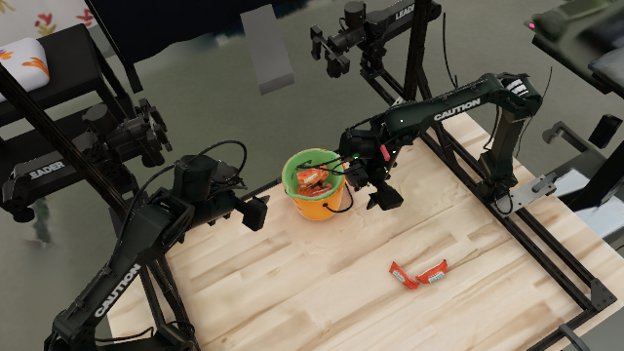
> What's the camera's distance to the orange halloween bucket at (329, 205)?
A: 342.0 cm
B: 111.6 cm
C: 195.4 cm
B
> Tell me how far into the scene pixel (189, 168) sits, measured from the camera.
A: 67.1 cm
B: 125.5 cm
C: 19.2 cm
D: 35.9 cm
A
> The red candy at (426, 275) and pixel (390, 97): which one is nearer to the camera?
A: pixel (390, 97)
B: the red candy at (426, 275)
B
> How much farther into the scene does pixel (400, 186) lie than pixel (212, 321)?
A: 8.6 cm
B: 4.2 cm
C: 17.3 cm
C
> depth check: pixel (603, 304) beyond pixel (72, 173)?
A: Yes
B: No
B
